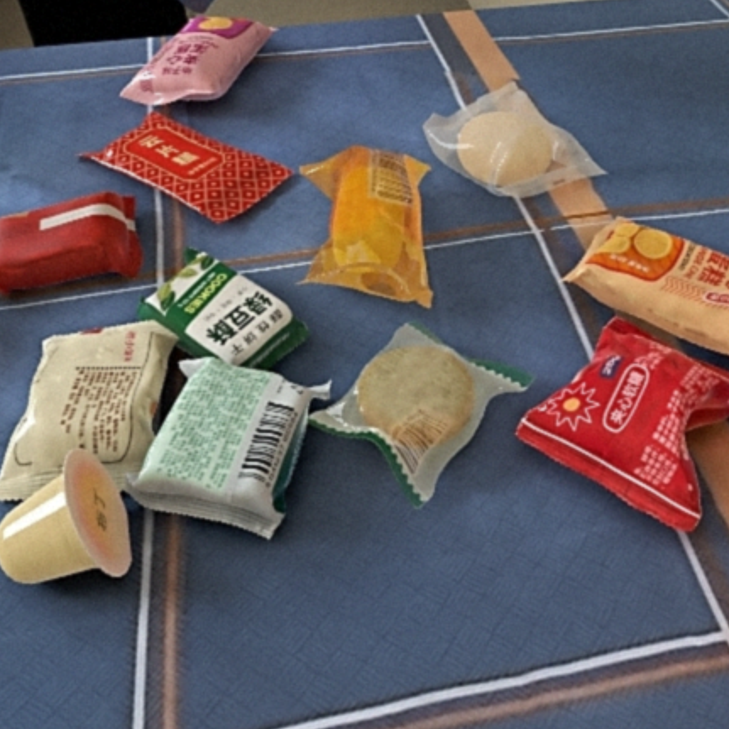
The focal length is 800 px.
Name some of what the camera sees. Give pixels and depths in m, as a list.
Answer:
- yellow wrapped cake [378,263]: 0.393 m
- red snack pack [49,230]: 0.422 m
- pink cake pack [215,63]: 0.513 m
- round pastry [427,396]: 0.341 m
- red snack bag [631,438]: 0.310 m
- mint green wrapped biscuit [230,454]: 0.323 m

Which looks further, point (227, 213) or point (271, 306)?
point (227, 213)

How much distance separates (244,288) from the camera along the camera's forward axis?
0.39m

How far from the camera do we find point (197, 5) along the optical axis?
446 mm

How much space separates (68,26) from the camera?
2.363ft

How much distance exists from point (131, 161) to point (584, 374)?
0.30 m

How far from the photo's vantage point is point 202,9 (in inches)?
17.58

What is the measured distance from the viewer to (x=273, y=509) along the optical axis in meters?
0.32

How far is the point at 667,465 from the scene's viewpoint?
0.30 metres

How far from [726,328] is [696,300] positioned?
19 millimetres

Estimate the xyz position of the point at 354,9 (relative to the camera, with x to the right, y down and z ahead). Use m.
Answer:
(-0.030, -1.007, 2.173)

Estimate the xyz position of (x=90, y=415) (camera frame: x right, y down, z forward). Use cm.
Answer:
(-11.2, 1.9, 34.9)

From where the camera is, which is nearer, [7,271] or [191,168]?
[7,271]

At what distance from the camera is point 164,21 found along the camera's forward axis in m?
0.73

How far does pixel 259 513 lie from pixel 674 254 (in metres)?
0.23

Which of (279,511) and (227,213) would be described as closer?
(279,511)

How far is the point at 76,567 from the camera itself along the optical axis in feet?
1.00

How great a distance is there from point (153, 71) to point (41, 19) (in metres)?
0.28
